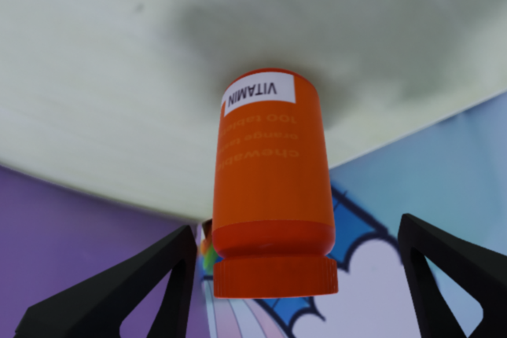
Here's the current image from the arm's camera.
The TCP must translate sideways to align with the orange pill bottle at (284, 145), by four millimetres to the left.
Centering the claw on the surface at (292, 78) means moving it zero millimetres to the left and fifty-four millimetres up.
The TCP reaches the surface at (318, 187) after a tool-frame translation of nine millimetres to the right, nineteen millimetres up and five millimetres forward.
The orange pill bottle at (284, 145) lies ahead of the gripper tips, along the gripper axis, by thirteen millimetres.
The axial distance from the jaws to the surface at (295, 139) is seventeen millimetres.
